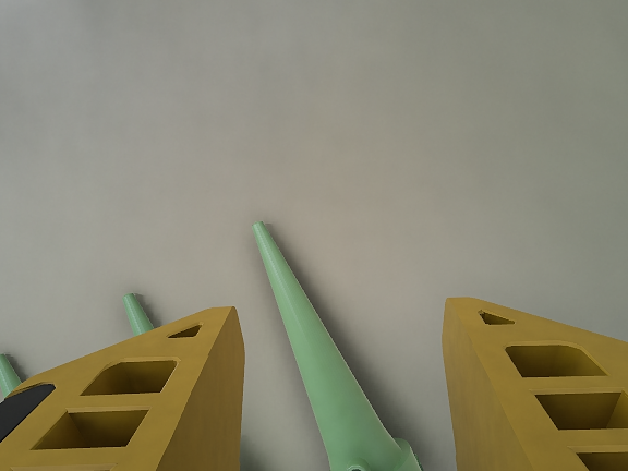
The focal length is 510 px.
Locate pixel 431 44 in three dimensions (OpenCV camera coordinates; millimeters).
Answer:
(34, -55, 146)

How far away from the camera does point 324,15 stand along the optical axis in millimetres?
148

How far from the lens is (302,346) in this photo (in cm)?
15.3

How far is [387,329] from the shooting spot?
163 mm

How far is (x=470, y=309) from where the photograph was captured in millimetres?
86

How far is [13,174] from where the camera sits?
6.69 inches

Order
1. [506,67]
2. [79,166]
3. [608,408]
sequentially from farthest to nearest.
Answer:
[79,166], [506,67], [608,408]

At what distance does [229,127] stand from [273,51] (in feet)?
0.086

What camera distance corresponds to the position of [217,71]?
155 mm

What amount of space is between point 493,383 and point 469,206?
3.83 inches

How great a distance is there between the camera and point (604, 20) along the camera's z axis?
0.457ft

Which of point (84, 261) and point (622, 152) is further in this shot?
point (84, 261)

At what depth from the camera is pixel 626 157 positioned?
145 millimetres

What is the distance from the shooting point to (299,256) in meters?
0.163

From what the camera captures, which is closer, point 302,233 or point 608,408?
point 608,408

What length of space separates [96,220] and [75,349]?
0.047 meters

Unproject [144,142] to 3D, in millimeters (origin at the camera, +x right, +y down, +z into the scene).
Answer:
(-54, -30, 162)

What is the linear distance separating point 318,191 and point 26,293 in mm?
109

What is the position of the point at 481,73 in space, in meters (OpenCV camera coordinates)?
(0.049, -0.047, 0.146)

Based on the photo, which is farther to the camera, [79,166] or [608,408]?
[79,166]

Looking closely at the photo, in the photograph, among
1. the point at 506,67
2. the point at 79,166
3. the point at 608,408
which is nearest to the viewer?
the point at 608,408

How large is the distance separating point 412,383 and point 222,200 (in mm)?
86

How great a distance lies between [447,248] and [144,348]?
10.4 cm
